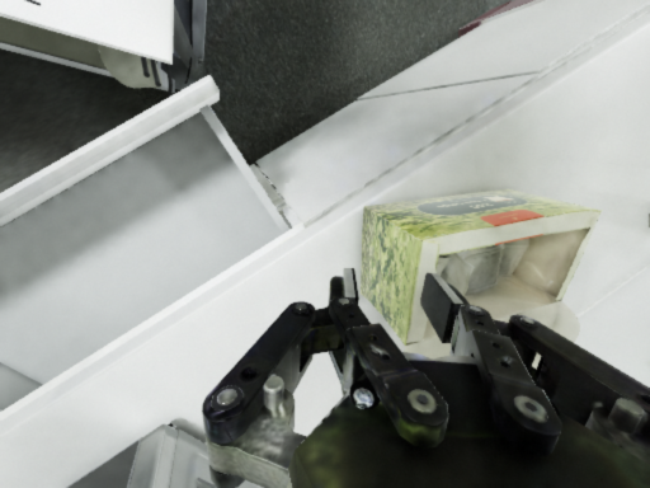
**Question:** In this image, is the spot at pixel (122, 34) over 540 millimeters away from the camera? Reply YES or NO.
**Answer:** NO

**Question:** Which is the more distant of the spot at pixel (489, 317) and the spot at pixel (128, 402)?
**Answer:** the spot at pixel (128, 402)

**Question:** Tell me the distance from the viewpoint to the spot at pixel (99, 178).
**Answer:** 412 millimeters

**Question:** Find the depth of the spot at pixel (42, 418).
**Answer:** 330 millimeters

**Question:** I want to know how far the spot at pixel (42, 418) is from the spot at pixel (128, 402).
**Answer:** 88 millimeters

